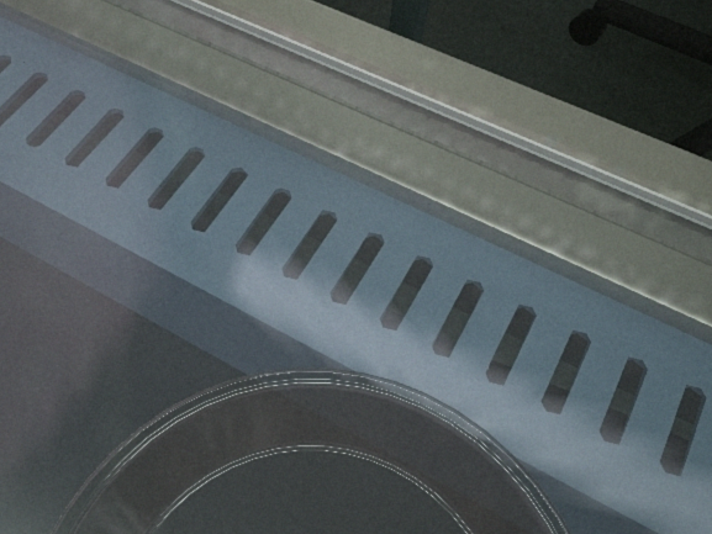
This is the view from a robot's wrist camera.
- Report the depth difference of point <557, 42> with respect to point <439, 78>.
- 1.08 m
- please estimate depth for point <652, 78>
- 1.22 m
- Camera-to-point <490, 58> range?
- 1.22 m
- Tell me how far into the scene point <687, 33> sits, measured from the camera.
- 1.11 m
- Guess how far point <553, 32> is from the lens.
- 1.26 m
- Tell me the distance from the viewpoint to point <676, 86>.
- 1.21 m
- Between point <439, 78> and point <652, 78>, what's the distance?
- 1.19 m
